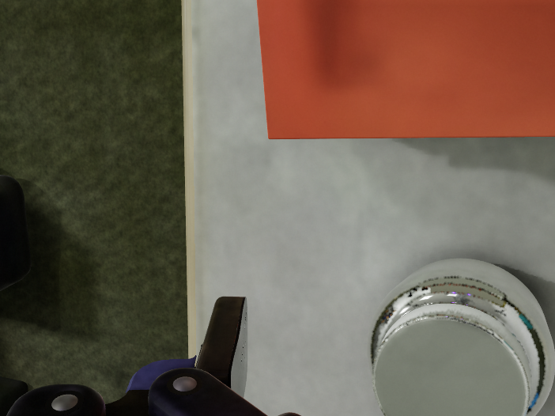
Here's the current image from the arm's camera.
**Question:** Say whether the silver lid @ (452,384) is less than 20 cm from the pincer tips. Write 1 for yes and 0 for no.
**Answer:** 1

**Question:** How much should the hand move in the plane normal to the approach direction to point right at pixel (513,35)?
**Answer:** 3.1 cm right, then 6.7 cm up

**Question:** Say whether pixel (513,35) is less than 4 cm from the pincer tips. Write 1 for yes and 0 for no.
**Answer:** 0

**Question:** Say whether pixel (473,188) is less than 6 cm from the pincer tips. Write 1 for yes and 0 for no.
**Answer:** 0

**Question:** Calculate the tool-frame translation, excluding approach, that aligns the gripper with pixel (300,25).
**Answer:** 3.2 cm left, then 6.9 cm up

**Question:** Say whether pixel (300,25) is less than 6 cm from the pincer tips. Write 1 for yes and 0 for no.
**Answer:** 0

